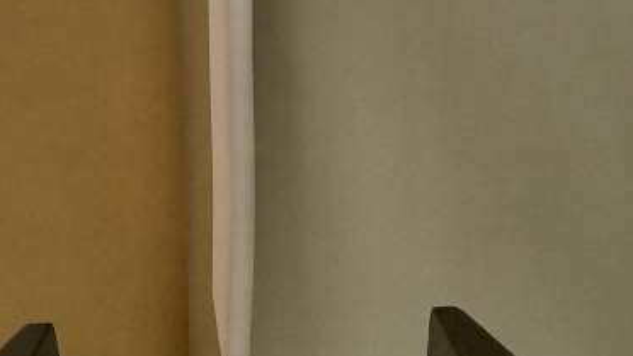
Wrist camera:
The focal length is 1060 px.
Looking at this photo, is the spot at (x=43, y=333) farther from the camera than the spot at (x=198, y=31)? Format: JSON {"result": false}
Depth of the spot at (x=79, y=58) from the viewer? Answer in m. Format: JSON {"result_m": 0.147}
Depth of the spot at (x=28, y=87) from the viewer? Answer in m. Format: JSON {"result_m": 0.147}
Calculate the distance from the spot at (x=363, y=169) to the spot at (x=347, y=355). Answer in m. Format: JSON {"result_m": 0.029}
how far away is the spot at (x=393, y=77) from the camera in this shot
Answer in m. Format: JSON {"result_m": 0.160}
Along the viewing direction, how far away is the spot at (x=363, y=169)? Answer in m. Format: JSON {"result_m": 0.162}
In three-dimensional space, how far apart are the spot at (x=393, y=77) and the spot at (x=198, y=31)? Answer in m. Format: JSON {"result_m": 0.036}
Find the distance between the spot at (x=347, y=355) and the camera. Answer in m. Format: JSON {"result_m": 0.166}
